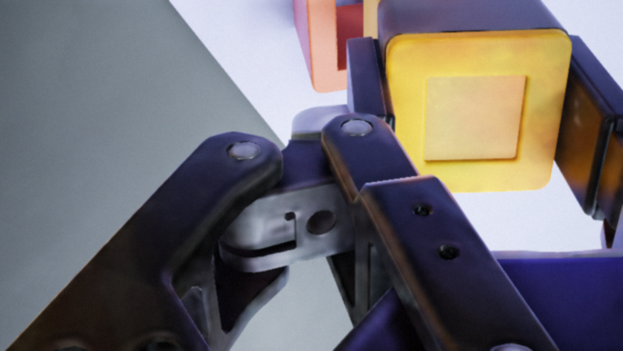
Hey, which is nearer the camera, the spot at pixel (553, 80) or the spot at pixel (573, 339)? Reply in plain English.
The nearer one is the spot at pixel (573, 339).
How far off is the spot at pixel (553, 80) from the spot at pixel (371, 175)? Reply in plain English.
approx 5.2 cm
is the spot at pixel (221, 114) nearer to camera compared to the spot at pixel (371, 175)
nope
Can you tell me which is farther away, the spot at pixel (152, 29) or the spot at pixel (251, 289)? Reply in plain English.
The spot at pixel (152, 29) lies farther out.
